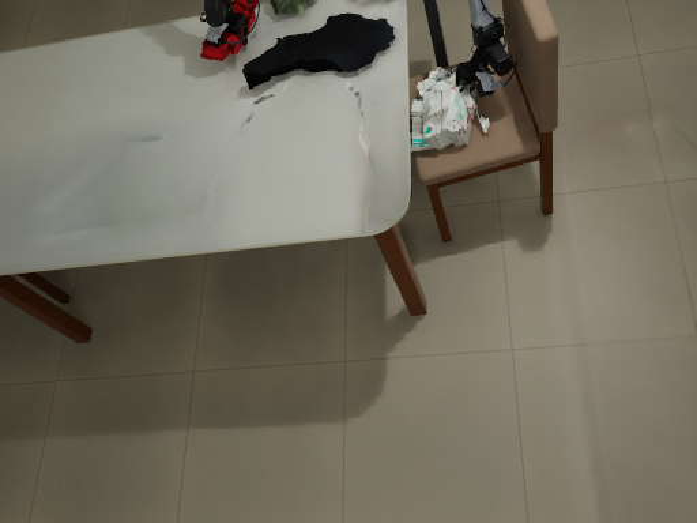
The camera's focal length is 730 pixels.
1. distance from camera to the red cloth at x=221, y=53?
8 feet
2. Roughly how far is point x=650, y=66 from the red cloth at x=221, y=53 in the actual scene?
6 feet
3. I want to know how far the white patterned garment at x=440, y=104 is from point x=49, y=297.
6 feet
